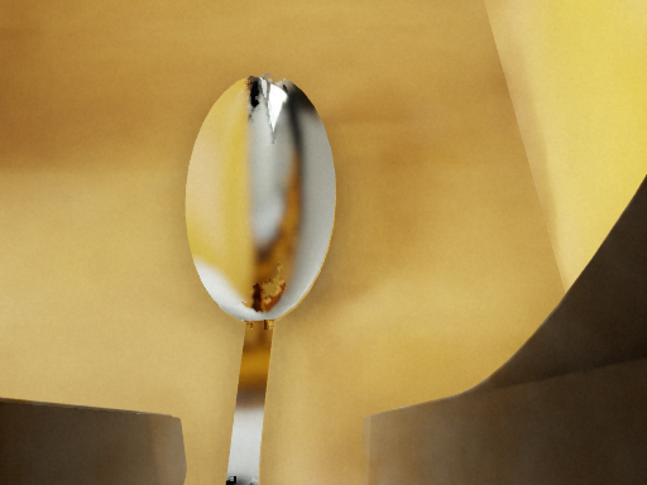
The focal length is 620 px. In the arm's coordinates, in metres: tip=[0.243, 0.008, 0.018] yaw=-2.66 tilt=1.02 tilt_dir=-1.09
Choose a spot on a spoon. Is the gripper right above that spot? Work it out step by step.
Spoon: at (267, 131)
Going straight down, the gripper lands at: (280, 474)
Gap right in the image: about -0.006 m
Gap up in the image: about 0.081 m
Image right, in the arm's axes = (cos(yaw), sin(yaw)) = (cos(-2.66), sin(-2.66)) = (-0.886, -0.463)
Image up, in the arm's axes = (-sin(yaw), cos(yaw)) = (0.463, -0.886)
Move = gap right * image right + gap up * image up = -0.006 * (-0.886, -0.463) + 0.081 * (0.463, -0.886) = (0.043, -0.069) m
Target = tip + move = (0.243, 0.008) + (0.043, -0.069) = (0.286, -0.061) m
Distance to move = sqrt(0.043^2 + (-0.069)^2) = 0.081 m
Lined up (within 0.02 m)? 0.081 >= 0.02, so no
